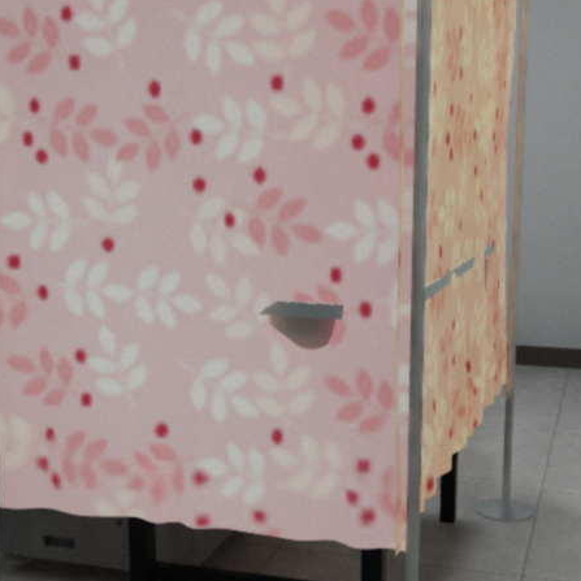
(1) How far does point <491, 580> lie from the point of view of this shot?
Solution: 2.35 m.
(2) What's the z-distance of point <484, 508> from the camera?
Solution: 2.77 m.
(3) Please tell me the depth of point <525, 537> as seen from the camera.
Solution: 2.59 m.
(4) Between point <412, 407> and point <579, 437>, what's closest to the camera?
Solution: Point <412, 407>.
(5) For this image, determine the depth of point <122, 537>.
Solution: 2.29 m.
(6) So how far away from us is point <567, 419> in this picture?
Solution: 3.65 m.
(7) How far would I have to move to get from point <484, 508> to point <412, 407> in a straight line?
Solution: 1.23 m.
